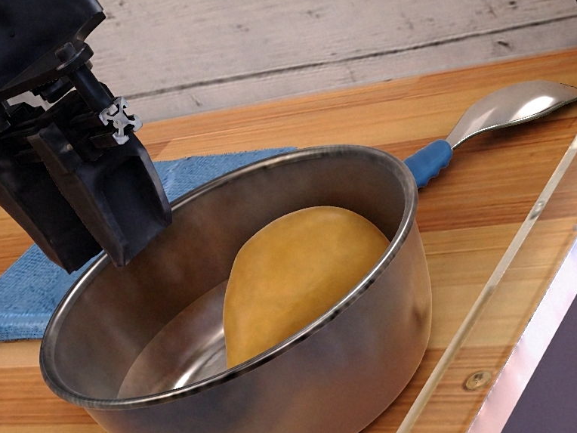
Q: Tell me how far into the scene the spoon at <530, 94> sits, measured from the camera.
A: 544 millimeters
B: 310 millimeters
A: A: 544 millimeters
Q: Tell me how far into the scene pixel <347, 301> sits, measured from the camera.
A: 97 millimeters
B: 255 millimeters
C: 413 millimeters
D: 157 millimeters
A: C: 413 millimeters
Q: checking depth order, pixel <69, 96> or pixel <534, 72> nearer the camera?
A: pixel <534, 72>
B: pixel <69, 96>
A: B: pixel <69, 96>
Q: How far away does pixel <418, 378> sit from the point where this was shot?
A: 246 millimeters
B: 840 millimeters
C: 455 millimeters
A: C: 455 millimeters
Q: Report the point-to-point distance between pixel <64, 120> and pixel <418, 378>.
A: 125 millimeters
B: 37 millimeters
C: 68 millimeters
A: A: 125 millimeters
